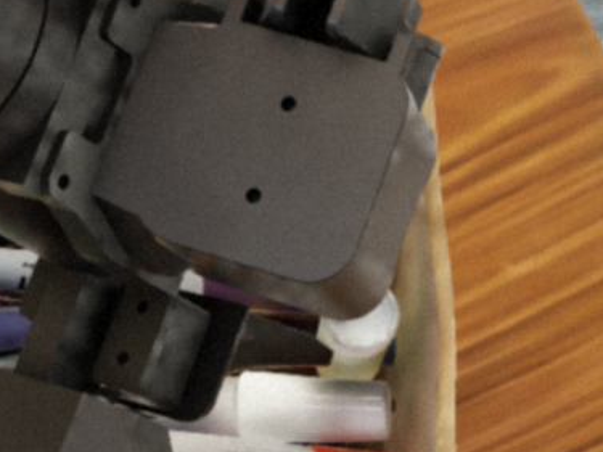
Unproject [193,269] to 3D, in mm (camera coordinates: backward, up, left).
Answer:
(-501, -9, 22)

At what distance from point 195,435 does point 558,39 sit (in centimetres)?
27.2

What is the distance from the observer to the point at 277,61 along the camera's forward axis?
0.48 metres

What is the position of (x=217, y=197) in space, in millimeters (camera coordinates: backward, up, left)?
(-480, 6, 17)

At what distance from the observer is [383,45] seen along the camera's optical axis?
48.4cm

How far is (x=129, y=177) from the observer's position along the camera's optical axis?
1.594 ft

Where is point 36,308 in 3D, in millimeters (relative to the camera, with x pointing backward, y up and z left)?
(-544, -18, 60)

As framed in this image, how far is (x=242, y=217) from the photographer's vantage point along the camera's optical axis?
478 millimetres

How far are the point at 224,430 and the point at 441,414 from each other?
0.352 ft

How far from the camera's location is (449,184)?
0.77 m

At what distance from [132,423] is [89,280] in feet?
0.12

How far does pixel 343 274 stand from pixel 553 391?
0.796ft

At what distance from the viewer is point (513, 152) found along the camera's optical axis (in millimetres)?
788

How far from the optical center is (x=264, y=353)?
571mm

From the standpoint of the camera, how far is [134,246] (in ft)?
1.62

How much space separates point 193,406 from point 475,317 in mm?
208

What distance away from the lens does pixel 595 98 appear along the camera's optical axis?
811 millimetres
